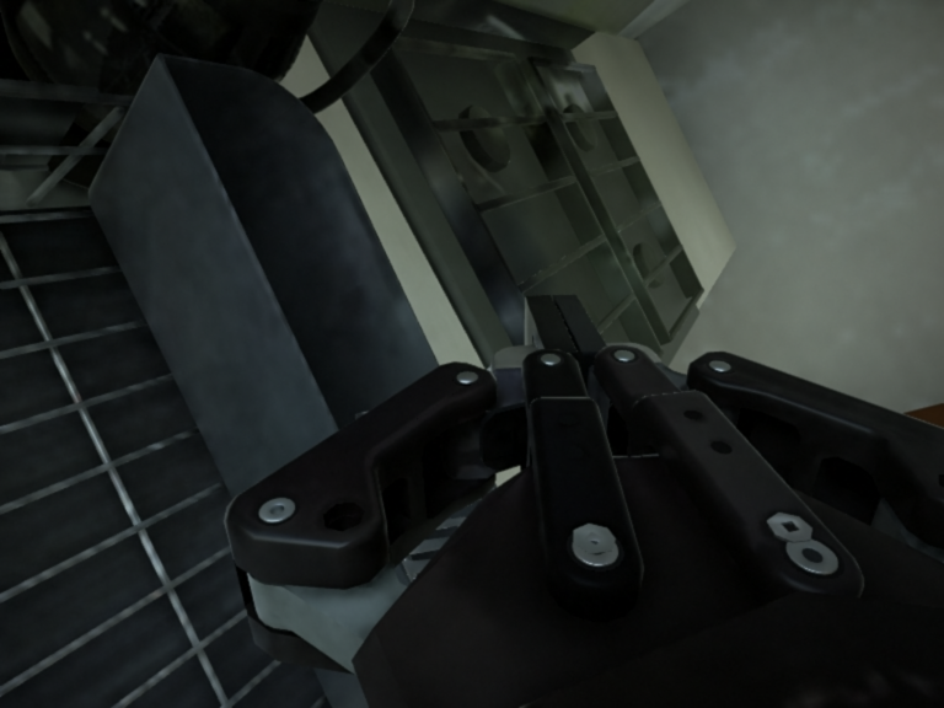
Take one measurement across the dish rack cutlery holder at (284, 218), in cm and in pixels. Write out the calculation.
Actual size ≈ 12.0 cm
Edge pixels: (138, 303), (360, 196)
Size in pixels = √((360 - 138)² + (303 - 196)²) = 246 px
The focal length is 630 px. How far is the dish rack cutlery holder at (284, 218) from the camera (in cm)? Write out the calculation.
Distance from the camera = focal length × actual size / size in pixels = 630 × 12.0 / 246 = 30.7 cm
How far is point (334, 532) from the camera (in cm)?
8.6
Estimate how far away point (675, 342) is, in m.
1.071
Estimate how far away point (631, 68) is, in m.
1.581
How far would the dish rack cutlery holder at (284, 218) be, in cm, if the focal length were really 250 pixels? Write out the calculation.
Distance from the camera = focal length × actual size / size in pixels = 250 × 12.0 / 246 = 12.2 cm
